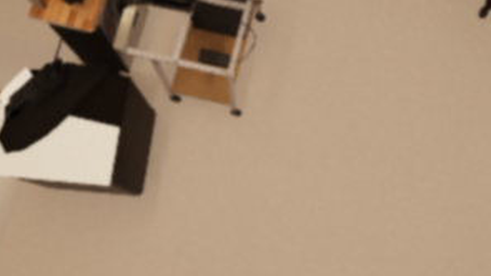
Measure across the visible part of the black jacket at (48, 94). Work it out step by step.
Actual size: about 19.6 cm
Edges: (33, 75), (67, 118)
Apparent size = sqrt((67 - 33)^2 + (118 - 75)^2) = 55 px
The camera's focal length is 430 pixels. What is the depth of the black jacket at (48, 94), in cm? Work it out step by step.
Distance from the camera = focal length * actual size / apparent size = 430 * 19.6 / 55 = 153.2 cm
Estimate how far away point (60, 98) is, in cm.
156.7
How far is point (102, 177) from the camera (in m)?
1.526
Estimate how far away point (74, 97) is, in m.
1.574
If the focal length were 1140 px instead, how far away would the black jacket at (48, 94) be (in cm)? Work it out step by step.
Distance from the camera = focal length * actual size / apparent size = 1140 * 19.6 / 55 = 406.3 cm
